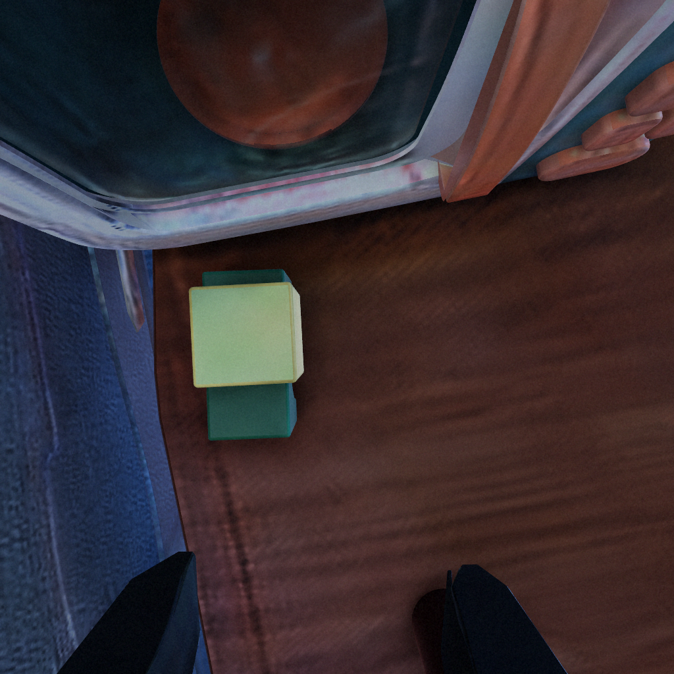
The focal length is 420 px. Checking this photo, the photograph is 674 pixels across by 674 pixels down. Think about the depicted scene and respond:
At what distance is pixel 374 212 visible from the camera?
18.1 centimetres

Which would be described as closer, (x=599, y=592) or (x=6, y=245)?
(x=599, y=592)

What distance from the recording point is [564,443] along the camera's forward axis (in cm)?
18.1

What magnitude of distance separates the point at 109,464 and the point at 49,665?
13.0cm

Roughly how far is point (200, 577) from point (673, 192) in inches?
10.38

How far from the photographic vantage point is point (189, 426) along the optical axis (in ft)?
0.589

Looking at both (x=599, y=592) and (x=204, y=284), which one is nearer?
(x=204, y=284)

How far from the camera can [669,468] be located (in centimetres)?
18.2

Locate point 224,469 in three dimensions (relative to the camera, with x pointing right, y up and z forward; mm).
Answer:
(-48, -57, 179)

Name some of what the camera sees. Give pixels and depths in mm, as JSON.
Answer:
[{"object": "yellow cube", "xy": [226, 341], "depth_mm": 120}]

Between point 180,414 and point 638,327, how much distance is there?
20.2cm

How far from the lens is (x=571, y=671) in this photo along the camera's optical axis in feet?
0.593

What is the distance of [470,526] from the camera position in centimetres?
18.1

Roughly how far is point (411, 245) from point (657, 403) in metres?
0.127

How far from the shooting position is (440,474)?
0.181 metres

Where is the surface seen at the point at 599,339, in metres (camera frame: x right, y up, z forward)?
(0.114, -0.001, 0.182)

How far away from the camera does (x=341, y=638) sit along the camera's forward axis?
0.180 metres

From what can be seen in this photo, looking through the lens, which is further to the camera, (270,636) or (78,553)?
(78,553)
